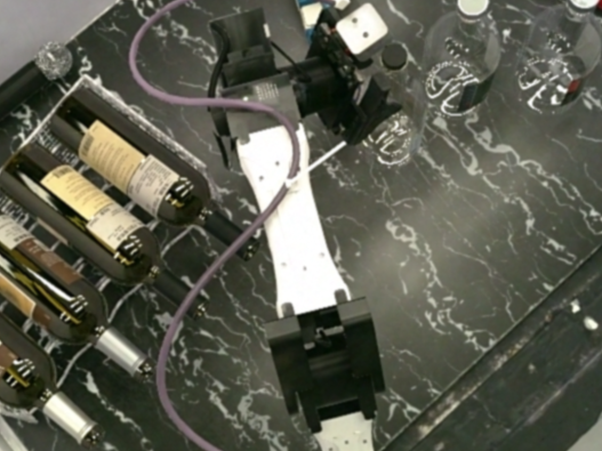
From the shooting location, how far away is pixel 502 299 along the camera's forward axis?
4.231ft

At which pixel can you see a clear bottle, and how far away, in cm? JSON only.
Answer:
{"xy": [452, 91], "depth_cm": 127.2}

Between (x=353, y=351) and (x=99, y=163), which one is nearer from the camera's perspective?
(x=353, y=351)

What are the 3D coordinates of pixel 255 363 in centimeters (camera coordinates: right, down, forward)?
(-5.8, 17.3, 128.1)

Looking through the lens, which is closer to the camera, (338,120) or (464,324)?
(338,120)

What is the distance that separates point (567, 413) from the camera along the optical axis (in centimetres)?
124.8

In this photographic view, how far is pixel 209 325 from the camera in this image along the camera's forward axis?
1297 mm

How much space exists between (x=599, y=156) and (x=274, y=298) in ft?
1.500

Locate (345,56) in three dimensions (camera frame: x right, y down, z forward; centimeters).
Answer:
(4.5, -17.2, 103.7)

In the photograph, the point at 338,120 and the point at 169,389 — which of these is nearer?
the point at 338,120

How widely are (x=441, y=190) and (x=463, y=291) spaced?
5.38 inches

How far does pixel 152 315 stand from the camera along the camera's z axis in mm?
1305

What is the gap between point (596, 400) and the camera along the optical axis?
4.097ft

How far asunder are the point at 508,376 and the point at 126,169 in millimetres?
527

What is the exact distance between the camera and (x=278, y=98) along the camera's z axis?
94.0 cm

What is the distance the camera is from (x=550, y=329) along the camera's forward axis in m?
1.277

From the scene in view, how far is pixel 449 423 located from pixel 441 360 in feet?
0.249

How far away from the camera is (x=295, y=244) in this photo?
2.908 ft
